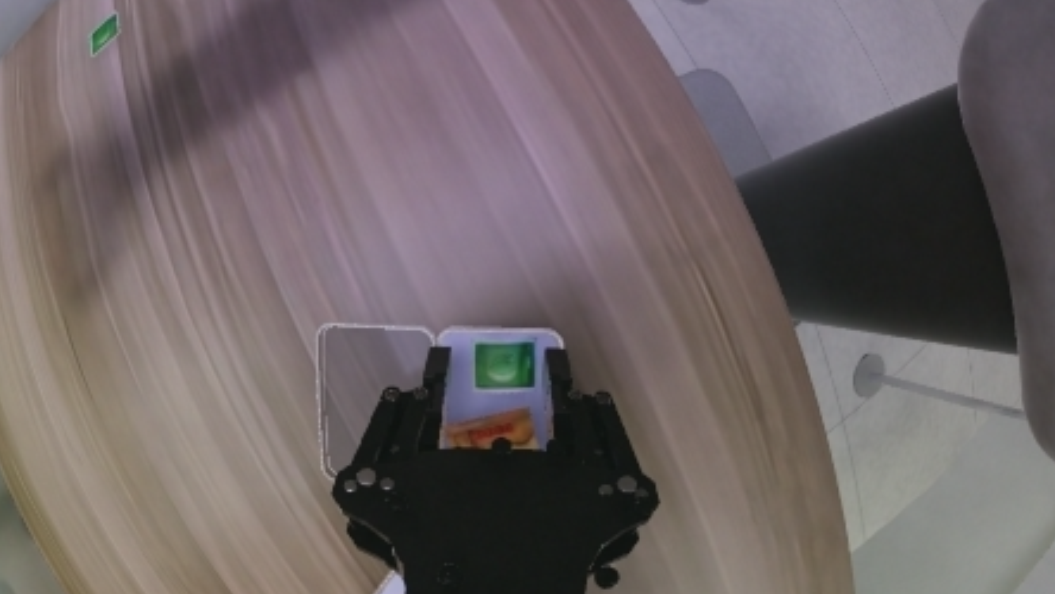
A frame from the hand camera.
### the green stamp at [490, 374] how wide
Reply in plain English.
From the image, the width of the green stamp at [490, 374] is estimated at 1.1 inches.

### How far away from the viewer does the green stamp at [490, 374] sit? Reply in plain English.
Looking through the camera, the green stamp at [490, 374] is about 8.2 inches away.

